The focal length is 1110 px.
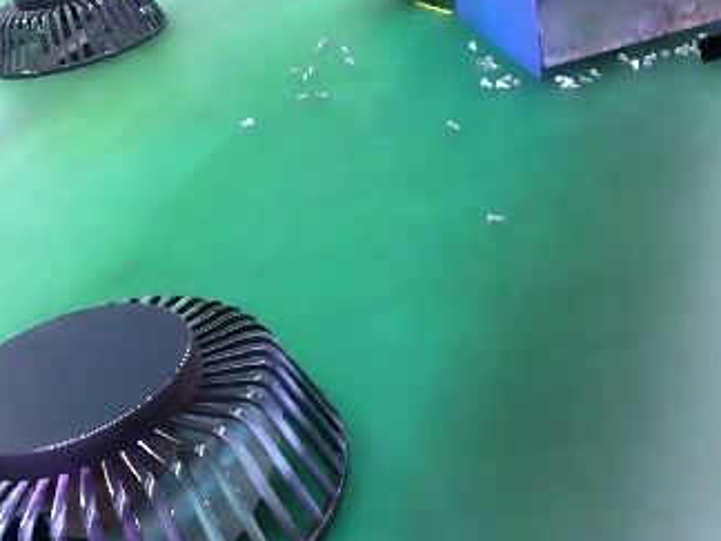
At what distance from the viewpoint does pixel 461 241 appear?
1.482 ft

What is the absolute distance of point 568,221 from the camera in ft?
1.467

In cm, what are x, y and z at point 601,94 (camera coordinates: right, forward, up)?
(12.2, 55.4, 8.9)

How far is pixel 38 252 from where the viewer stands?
0.532 metres

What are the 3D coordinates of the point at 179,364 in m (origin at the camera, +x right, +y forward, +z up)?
(-0.051, 0.317, -0.026)

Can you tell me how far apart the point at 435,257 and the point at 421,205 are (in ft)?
0.159

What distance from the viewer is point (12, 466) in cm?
29.8

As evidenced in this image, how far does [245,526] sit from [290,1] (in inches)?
24.35

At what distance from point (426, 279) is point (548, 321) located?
0.198ft

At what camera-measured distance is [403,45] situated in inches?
27.23

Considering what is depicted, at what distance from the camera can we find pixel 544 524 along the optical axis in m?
0.306

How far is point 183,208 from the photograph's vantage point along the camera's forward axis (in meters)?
0.542

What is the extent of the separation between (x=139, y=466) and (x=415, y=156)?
277 millimetres

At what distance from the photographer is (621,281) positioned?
400 mm

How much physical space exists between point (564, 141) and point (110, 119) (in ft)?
1.007

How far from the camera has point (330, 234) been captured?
0.482m

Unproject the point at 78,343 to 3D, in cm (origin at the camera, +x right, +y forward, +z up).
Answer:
(-8.5, 33.9, -2.2)
